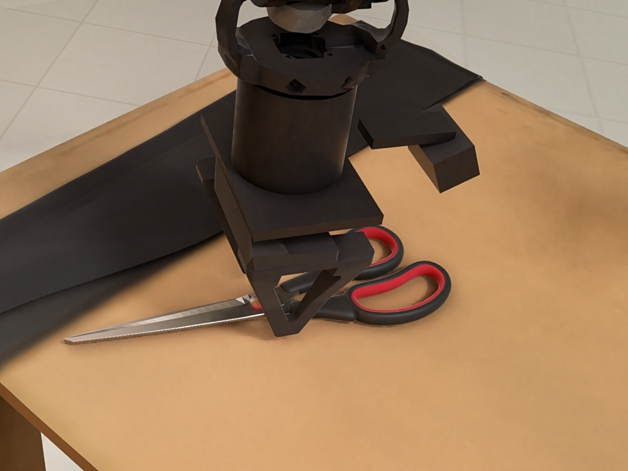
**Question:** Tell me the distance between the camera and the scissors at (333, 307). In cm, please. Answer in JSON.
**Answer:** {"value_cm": 49.9}

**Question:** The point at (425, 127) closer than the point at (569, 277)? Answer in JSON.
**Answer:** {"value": true}

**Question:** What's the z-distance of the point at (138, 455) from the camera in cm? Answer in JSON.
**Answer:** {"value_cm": 41.8}

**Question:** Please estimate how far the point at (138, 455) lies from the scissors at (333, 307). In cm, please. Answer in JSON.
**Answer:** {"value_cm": 14.4}

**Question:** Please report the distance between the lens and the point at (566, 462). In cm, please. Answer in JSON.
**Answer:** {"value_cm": 44.7}

